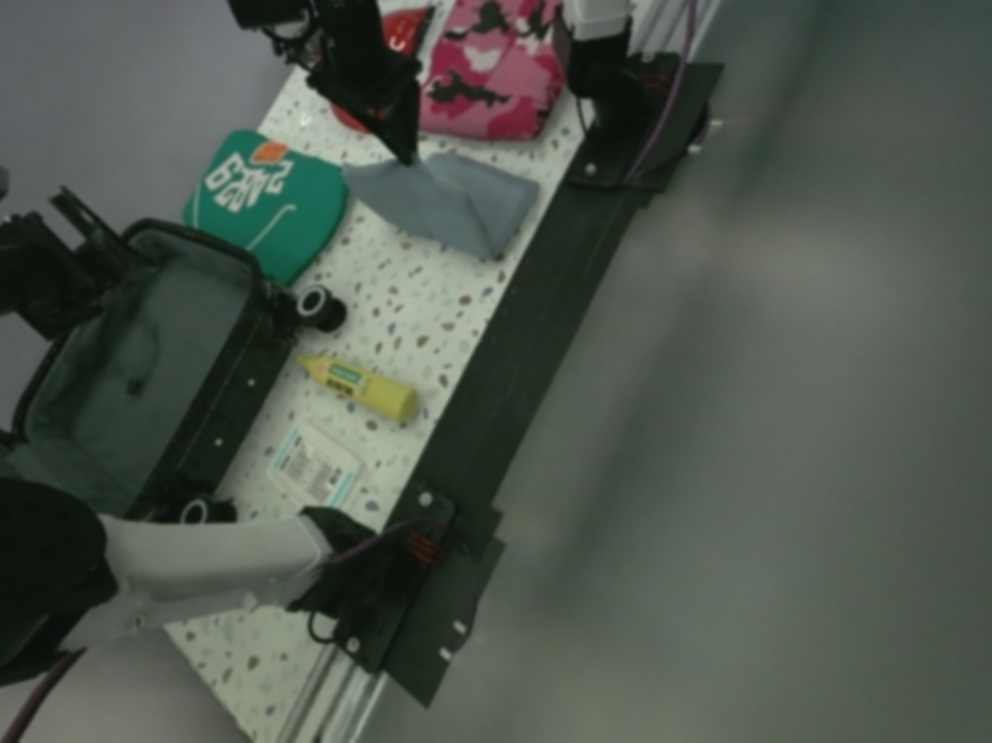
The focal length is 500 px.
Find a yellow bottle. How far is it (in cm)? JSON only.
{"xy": [343, 382], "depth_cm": 65.6}
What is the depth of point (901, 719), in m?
0.36
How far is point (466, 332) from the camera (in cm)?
63.7
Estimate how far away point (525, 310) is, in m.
0.61
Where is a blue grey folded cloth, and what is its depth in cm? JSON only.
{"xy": [488, 207], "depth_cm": 67.7}
